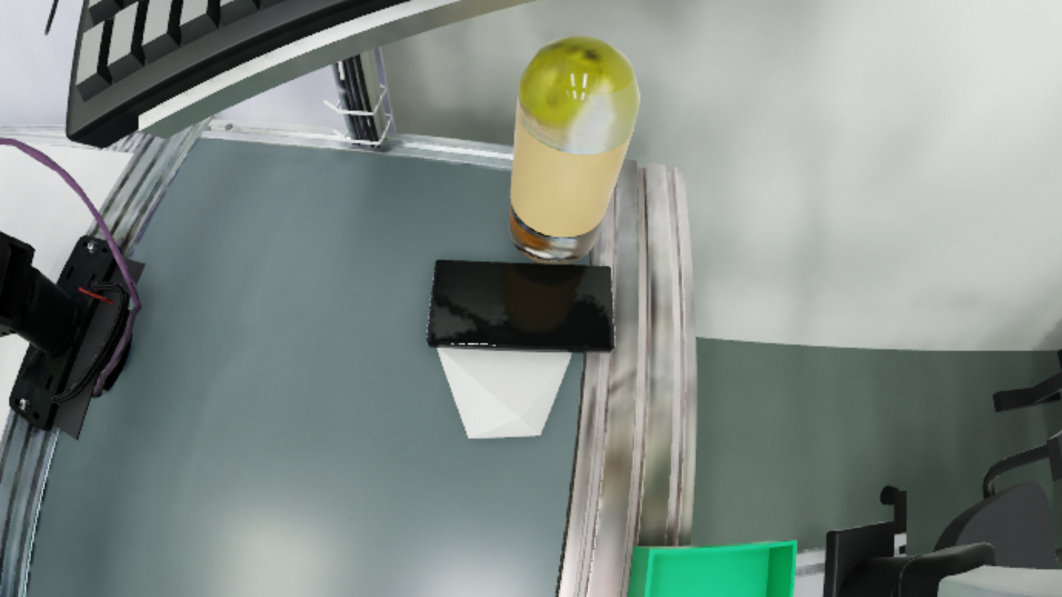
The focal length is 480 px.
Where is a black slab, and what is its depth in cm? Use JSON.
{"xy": [474, 303], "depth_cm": 34.8}
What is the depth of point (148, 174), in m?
0.43
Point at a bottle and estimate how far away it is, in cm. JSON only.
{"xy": [584, 137], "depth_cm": 25.7}
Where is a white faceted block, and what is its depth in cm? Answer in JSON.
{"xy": [490, 402], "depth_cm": 30.6}
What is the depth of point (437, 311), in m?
0.34
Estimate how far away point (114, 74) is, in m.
0.09
